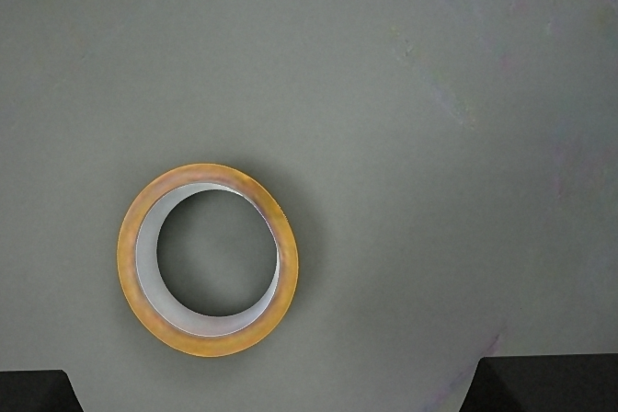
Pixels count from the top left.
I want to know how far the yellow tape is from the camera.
I'd estimate 0.211 metres.
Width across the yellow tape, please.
I'd estimate 0.090 metres.
